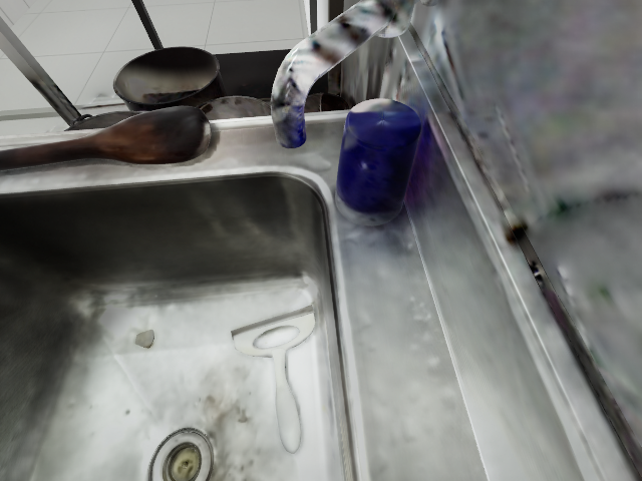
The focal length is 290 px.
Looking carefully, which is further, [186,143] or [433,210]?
[186,143]

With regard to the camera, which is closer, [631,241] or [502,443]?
[631,241]

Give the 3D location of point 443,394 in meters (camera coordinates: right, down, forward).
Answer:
(0.099, 0.124, 0.233)

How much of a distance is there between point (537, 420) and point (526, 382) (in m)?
0.018

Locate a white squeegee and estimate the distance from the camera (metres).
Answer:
[293,442], 0.464 metres

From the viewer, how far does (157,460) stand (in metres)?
0.478

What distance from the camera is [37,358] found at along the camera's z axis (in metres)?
0.511

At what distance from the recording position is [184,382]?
0.531 meters

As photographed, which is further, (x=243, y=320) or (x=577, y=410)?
(x=243, y=320)

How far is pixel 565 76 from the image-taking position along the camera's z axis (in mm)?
139

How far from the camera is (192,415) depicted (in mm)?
509

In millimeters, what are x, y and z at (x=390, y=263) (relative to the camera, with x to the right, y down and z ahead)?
(71, 23, 294)

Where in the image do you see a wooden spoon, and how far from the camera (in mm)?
[140,144], 359 mm

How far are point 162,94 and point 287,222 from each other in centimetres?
88.3

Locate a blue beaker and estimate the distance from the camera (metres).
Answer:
(384, 127), 0.241 metres

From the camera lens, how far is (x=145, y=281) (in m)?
0.570

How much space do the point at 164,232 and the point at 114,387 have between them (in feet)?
1.050

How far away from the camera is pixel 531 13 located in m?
0.155

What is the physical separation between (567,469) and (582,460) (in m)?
0.014

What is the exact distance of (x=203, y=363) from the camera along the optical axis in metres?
0.545
